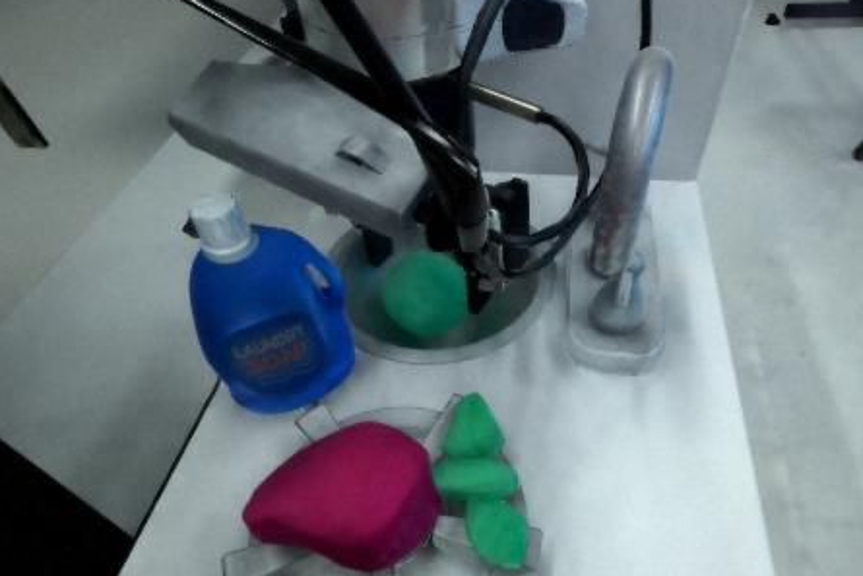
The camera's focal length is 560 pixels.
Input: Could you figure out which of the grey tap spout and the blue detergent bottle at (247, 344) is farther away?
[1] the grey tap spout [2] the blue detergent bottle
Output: 2
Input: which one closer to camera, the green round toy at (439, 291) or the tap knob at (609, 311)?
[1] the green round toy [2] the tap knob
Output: 2
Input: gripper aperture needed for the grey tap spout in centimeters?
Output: 1.9 cm
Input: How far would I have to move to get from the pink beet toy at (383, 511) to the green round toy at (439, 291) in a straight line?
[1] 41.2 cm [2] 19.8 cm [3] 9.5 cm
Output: 2
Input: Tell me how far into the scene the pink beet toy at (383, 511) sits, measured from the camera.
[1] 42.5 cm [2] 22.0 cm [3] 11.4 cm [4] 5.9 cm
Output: 2
